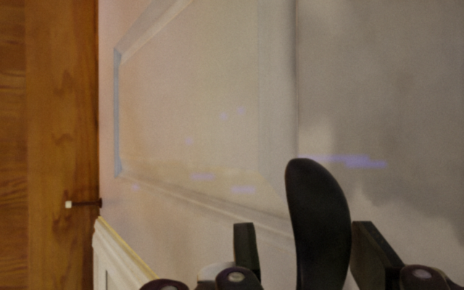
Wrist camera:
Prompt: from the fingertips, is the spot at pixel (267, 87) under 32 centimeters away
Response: Yep

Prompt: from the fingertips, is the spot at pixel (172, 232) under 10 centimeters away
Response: Nope

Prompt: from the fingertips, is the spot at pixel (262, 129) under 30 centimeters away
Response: Yep

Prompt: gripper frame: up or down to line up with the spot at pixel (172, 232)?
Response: Down

